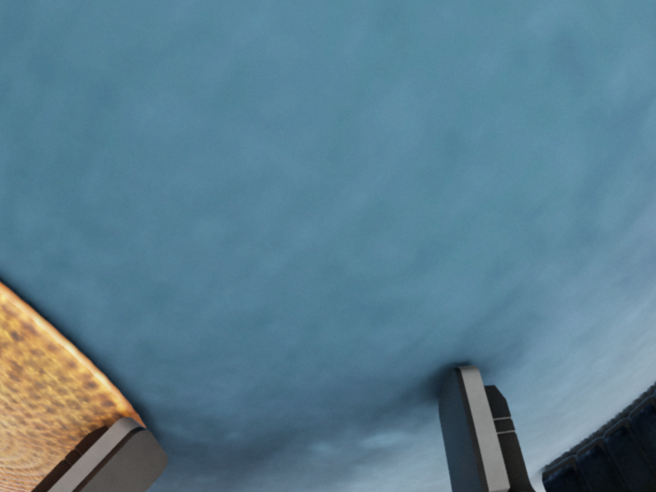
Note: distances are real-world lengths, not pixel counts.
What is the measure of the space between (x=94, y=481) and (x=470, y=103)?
0.11m

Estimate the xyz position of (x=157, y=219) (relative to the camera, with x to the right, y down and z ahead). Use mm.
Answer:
(-29, -4, 65)

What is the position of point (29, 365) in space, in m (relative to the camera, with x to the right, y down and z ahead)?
(-0.070, 0.028, 0.075)

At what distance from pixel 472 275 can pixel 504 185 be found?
0.02 meters

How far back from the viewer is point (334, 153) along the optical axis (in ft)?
0.21

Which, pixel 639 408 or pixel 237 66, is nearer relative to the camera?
pixel 237 66

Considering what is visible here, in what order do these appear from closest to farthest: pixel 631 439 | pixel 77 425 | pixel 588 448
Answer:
pixel 77 425
pixel 631 439
pixel 588 448

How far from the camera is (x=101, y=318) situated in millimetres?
76

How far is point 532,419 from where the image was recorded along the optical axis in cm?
13.8

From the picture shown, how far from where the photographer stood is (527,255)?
83mm

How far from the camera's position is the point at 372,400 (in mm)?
107

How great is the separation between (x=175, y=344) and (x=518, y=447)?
0.273 feet

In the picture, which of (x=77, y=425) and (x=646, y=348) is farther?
(x=646, y=348)

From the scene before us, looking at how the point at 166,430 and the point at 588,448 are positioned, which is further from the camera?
the point at 588,448

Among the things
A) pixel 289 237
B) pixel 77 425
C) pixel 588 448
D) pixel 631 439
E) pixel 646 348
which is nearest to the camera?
pixel 289 237

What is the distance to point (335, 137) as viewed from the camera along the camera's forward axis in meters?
0.06

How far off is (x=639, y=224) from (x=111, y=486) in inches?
5.77

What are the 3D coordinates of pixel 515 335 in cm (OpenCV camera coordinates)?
(5.0, 2.4, 10.0)

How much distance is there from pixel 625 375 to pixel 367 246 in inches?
5.78

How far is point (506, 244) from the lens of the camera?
3.14 inches

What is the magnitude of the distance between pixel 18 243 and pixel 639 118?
0.13 meters

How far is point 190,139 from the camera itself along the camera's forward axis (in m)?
0.06

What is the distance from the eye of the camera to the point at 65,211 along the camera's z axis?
0.06m
